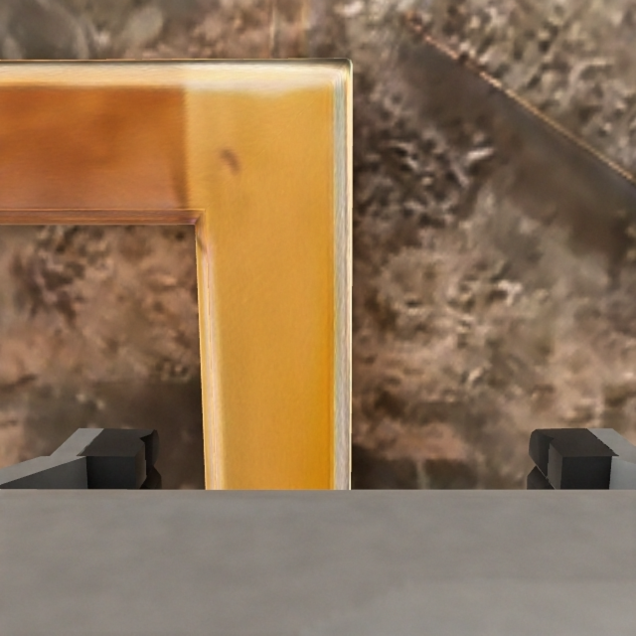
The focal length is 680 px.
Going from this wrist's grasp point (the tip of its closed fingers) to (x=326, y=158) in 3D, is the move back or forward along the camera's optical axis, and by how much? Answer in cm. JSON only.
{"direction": "forward", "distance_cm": 4.1}

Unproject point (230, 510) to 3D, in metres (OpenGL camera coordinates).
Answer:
(-0.010, -0.021, -0.073)

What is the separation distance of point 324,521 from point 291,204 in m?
0.118

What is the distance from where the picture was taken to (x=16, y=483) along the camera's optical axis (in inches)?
4.01

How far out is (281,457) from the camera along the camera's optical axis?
190 millimetres

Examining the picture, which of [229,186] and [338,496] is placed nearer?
[338,496]

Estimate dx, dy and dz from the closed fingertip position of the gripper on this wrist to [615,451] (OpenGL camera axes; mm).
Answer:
(46, 6, 18)

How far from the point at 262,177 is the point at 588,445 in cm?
10.3

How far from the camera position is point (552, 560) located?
6.4cm

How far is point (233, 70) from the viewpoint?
0.566ft

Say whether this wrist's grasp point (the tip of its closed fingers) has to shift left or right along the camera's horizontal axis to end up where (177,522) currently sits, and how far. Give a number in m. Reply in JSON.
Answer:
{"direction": "left", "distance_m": 0.020}

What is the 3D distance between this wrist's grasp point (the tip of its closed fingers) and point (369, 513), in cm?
6.2

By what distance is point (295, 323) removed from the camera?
18.3 cm

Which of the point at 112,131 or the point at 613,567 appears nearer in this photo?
the point at 613,567

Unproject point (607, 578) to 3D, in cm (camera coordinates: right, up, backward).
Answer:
(2.6, -2.3, -6.1)

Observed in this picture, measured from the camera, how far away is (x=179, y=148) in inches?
6.86

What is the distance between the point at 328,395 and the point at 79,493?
0.112 meters

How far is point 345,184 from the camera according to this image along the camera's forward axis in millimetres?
178

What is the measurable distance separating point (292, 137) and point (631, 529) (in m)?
0.130

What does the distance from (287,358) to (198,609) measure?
129 mm

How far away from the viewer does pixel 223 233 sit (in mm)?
178

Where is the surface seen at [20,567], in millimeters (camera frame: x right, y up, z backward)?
(-28, -23, -63)

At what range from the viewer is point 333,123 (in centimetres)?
17.3

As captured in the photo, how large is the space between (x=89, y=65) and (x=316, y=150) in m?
0.062

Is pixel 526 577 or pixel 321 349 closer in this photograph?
pixel 526 577
